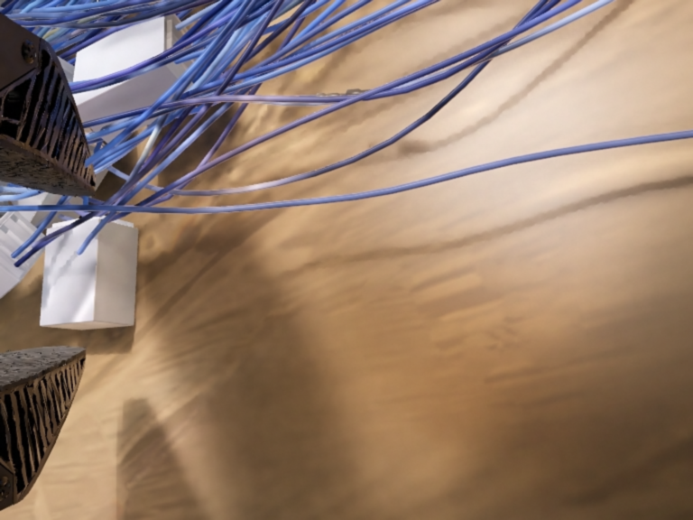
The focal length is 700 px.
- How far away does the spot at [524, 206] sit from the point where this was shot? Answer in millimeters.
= 163
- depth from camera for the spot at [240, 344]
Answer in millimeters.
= 199
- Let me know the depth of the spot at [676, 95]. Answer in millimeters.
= 150
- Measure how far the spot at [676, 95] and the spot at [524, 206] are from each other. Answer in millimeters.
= 39
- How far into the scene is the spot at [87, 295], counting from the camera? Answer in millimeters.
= 210
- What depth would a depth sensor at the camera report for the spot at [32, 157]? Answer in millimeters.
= 148
